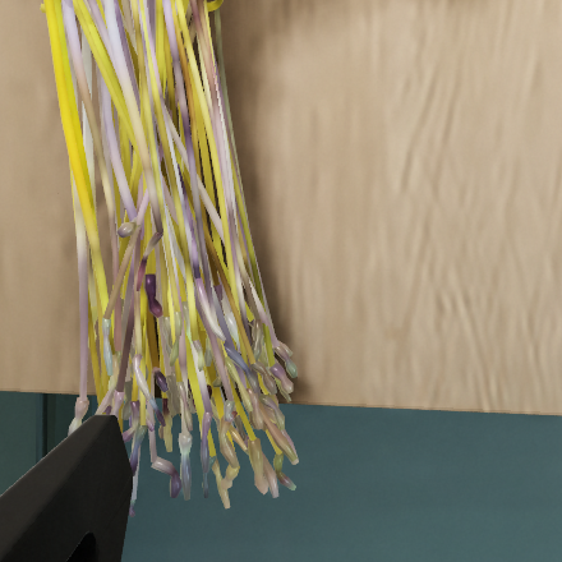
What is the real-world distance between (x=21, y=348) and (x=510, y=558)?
2.945ft

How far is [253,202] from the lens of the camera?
18.7 centimetres

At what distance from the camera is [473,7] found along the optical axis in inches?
7.01

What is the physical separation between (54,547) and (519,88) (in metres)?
0.13

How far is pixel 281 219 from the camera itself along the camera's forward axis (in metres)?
0.19

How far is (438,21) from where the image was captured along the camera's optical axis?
0.18 meters

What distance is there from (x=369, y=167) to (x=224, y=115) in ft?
0.12

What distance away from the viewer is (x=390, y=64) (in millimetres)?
181

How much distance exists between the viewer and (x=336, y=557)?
0.99 metres

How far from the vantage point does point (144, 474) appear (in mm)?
1010

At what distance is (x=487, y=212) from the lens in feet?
0.59

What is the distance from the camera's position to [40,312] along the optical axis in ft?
0.64

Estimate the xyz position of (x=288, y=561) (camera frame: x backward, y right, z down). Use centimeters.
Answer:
(-100.1, 1.1, 32.5)

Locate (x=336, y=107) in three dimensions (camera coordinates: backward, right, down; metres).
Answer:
(-0.183, 0.012, -0.038)

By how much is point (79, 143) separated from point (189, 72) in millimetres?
25

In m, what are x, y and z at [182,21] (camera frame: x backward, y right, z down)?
(-0.153, -0.017, -0.046)
